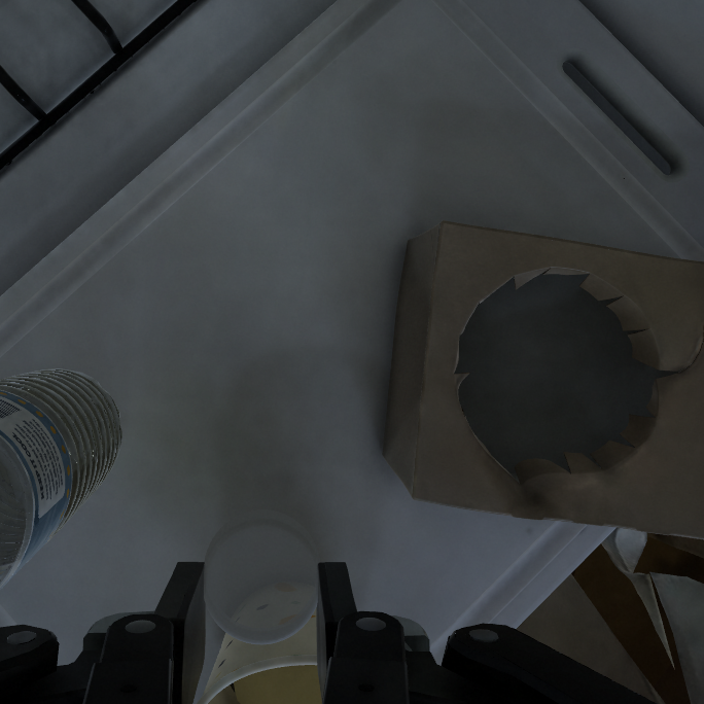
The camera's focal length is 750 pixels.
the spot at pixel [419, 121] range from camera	37cm
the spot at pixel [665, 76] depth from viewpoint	39cm
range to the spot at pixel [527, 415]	39cm
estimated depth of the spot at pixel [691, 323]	31cm
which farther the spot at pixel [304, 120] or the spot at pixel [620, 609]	The spot at pixel [620, 609]
